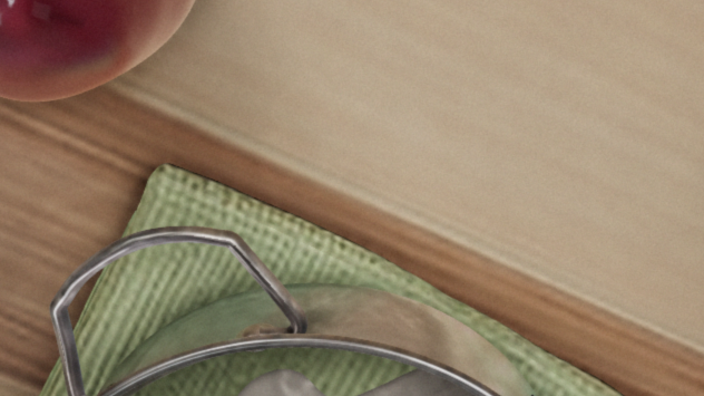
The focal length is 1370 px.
What's the distance to the spot at pixel [569, 58] from the camera position? Reply in plain English.
About 226mm from the camera.
Of the spot at pixel [91, 3] and the spot at pixel [0, 268], which has the smaller depth? Reply in plain English.
The spot at pixel [91, 3], by the look of it.
closer to camera: the spot at pixel [119, 114] or the spot at pixel [10, 59]? Reply in plain English.
The nearer one is the spot at pixel [10, 59].
Distance of the spot at pixel [569, 58] relative to the spot at pixel [159, 349]? Reply in plain English.
Around 83mm.
How distant is the spot at pixel [397, 39] from the spot at pixel [91, 3]? Reply in plain English.
My estimate is 61mm.
